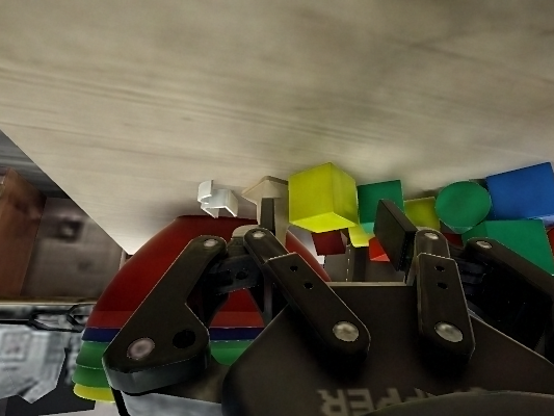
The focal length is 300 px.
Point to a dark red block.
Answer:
(325, 243)

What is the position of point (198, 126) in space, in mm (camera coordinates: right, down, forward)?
(-35, -36, 133)

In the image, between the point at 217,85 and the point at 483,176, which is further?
the point at 483,176

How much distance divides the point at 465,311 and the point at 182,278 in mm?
82

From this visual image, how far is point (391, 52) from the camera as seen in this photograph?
0.09 m

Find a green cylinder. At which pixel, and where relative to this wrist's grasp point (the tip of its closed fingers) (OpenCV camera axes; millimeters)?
[465, 205], offset (86, -3, 7)

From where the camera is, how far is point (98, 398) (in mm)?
164

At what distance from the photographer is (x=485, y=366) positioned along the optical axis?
0.07m

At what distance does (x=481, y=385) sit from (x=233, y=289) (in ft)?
0.27

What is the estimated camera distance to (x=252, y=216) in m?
0.26

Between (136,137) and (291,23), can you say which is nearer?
(291,23)

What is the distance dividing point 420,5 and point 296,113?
0.06 meters

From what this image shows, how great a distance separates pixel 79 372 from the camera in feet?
0.58

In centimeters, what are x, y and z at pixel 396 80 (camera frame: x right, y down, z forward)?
(4.2, -4.5, 10.6)

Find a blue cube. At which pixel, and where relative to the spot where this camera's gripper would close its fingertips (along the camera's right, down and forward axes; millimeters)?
(509, 203), offset (103, -4, -6)

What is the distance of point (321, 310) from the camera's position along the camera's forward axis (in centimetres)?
7.8

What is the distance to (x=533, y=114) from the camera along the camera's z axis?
0.12m

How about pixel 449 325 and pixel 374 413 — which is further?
pixel 449 325

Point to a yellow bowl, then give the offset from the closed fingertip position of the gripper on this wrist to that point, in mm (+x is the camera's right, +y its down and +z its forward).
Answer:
[100, 395], offset (-122, 100, -7)

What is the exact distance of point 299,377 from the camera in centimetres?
6.9

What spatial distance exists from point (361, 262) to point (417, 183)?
139mm

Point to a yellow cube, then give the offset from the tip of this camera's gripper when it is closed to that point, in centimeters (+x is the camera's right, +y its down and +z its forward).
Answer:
(335, 206), offset (0.3, -0.3, -1.7)
